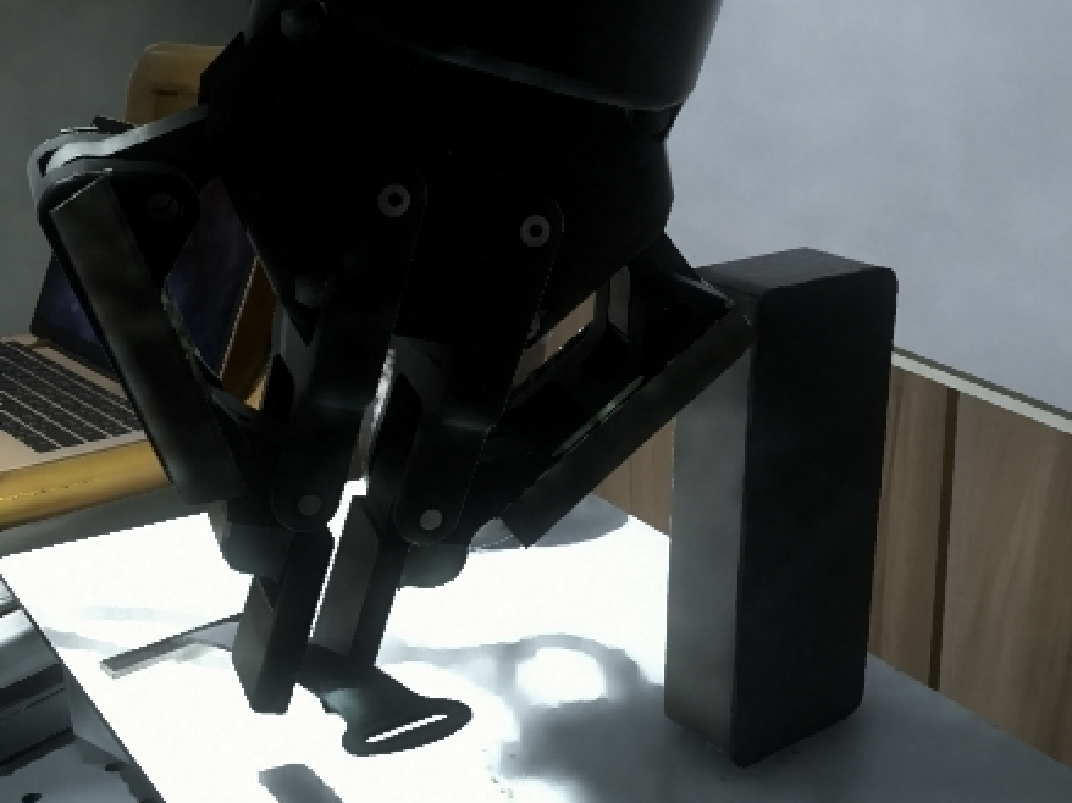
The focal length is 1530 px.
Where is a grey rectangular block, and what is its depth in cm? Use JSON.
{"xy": [741, 657], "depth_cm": 38.0}
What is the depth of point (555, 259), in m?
0.269
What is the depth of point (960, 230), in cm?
78.6
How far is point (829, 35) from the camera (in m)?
0.836
